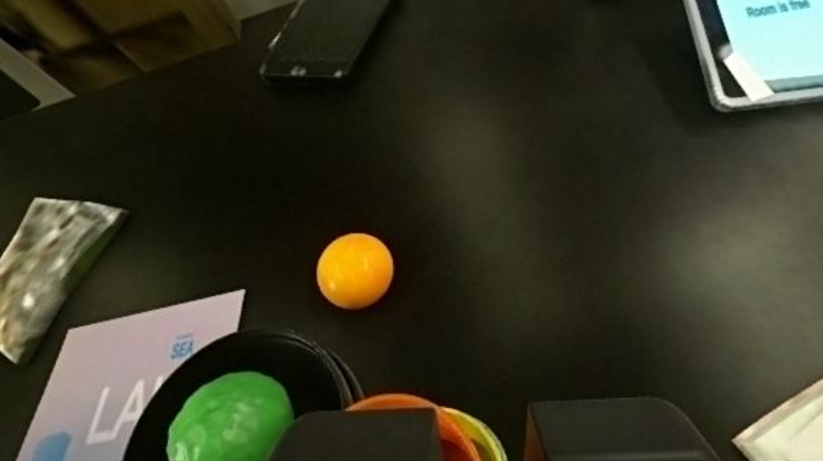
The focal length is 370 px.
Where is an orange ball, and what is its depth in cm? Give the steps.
Pixel: (340, 267)
Endpoints: (316, 271), (392, 271)
Span in the image = 392 - 316 = 76 px
True span ≈ 7.3 cm
Depth = focal length × true span / span in the image = 370 × 7.3 / 76 = 35.5 cm
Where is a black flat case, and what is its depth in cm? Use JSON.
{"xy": [353, 13], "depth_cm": 64.8}
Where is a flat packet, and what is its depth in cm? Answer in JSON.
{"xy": [30, 305], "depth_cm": 44.4}
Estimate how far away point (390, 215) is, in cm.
44.8
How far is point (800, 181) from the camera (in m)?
0.38
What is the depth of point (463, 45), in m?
0.59
